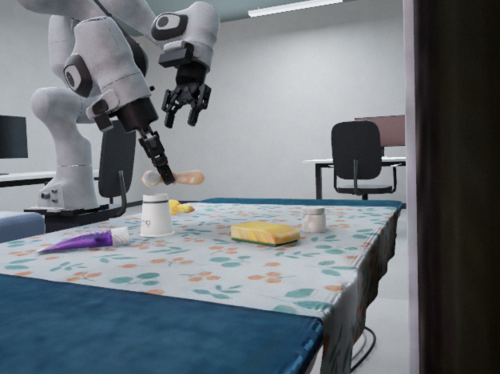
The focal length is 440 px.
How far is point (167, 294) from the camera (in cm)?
53.4
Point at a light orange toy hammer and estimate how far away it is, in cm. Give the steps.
Position in the image: (187, 179)
Edge pixels: (174, 177), (205, 177)
Size in pixels = 205 - 174 = 31 px
Actual size ≈ 6.3 cm
Depth = focal length × actual size / size in pixels = 440 × 6.3 / 31 = 89.4 cm
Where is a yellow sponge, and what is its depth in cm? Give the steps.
Position in the image: (275, 238)
Edge pixels: (231, 230), (299, 237)
Size in pixels = √((299 - 231)² + (237 - 230)²) = 68 px
Actual size ≈ 13.2 cm
Depth = focal length × actual size / size in pixels = 440 × 13.2 / 68 = 85.4 cm
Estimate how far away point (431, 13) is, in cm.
46.4
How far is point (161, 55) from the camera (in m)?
1.103
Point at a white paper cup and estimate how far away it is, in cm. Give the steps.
Position in the image: (162, 225)
Edge pixels: (157, 193), (157, 236)
Size in pixels = 236 - 193 = 43 px
Actual size ≈ 9.0 cm
Depth = focal length × actual size / size in pixels = 440 × 9.0 / 43 = 92.1 cm
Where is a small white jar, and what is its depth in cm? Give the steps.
Position in the image: (310, 222)
Edge pixels: (302, 222), (325, 222)
Size in pixels = 325 - 302 = 23 px
Actual size ≈ 4.9 cm
Depth = focal length × actual size / size in pixels = 440 × 4.9 / 23 = 93.7 cm
